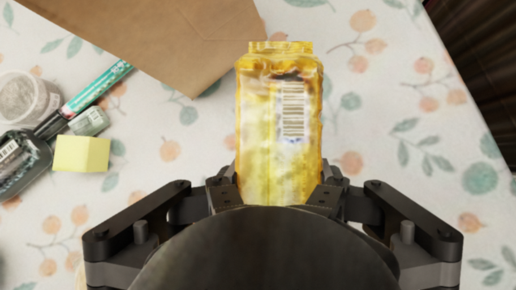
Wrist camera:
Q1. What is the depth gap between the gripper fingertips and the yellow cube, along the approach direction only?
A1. 10.5 cm

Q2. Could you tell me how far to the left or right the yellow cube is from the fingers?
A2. Left: 21.3 cm

